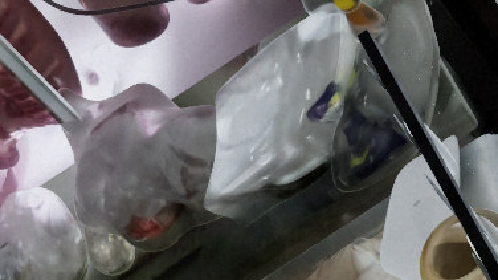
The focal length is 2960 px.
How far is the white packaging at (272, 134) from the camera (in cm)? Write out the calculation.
Real span: about 28.4 cm
Endpoints: (253, 221), (297, 23)
Span in the image = sqrt((297 - 253)^2 + (221 - 23)^2) = 203 px
Depth = focal length * real span / span in the image = 2960 * 28.4 / 203 = 414.1 cm
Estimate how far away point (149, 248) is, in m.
4.226
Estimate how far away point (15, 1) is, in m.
4.326
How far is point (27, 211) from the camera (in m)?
4.327
